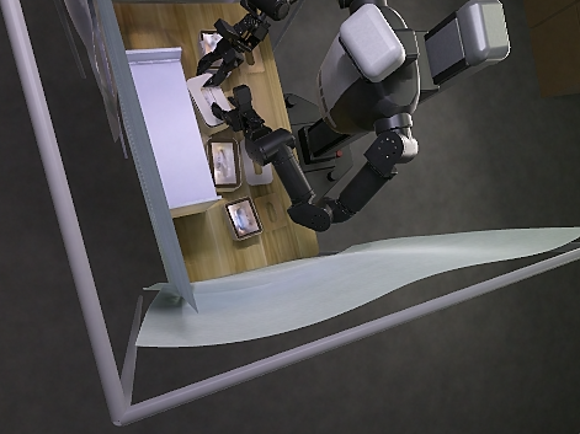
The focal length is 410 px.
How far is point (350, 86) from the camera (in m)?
1.130
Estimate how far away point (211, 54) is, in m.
1.372
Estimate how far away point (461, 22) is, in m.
1.046
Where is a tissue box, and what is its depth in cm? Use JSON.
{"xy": [239, 225], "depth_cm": 147.0}
